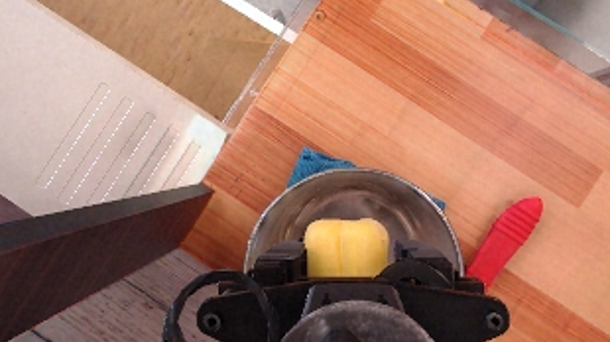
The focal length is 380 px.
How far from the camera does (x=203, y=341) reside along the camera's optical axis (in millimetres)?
205

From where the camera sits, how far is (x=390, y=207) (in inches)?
9.78

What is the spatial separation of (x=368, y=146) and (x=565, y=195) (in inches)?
5.37

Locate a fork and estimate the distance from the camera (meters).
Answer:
(500, 234), 0.238 meters

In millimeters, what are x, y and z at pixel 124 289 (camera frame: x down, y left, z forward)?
(58, 87, 207)

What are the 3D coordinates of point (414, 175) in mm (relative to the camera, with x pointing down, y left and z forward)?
(3, -76, 254)

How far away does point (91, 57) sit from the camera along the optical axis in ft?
0.917

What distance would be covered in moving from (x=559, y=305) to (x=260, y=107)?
24.2cm

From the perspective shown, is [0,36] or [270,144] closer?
[270,144]

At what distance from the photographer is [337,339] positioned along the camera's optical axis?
0.076 m

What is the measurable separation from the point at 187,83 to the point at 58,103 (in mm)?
131

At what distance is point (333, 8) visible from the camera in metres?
0.255

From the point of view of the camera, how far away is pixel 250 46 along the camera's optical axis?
1.267ft

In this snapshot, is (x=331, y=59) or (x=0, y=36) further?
(x=0, y=36)

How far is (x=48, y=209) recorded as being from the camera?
0.289 meters

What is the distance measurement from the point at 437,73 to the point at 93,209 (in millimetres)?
209

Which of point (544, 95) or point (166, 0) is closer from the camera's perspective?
point (544, 95)

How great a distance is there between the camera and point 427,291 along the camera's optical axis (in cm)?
12.5
